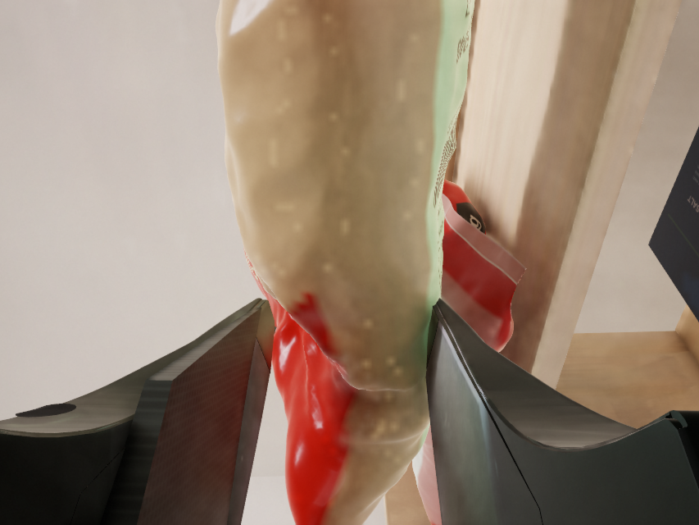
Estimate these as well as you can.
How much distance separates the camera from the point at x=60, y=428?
Approx. 0.066 meters.
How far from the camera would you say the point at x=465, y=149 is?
Approx. 0.381 meters.
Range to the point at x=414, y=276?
Approx. 0.127 meters.
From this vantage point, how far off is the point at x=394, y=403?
Approx. 0.141 meters.
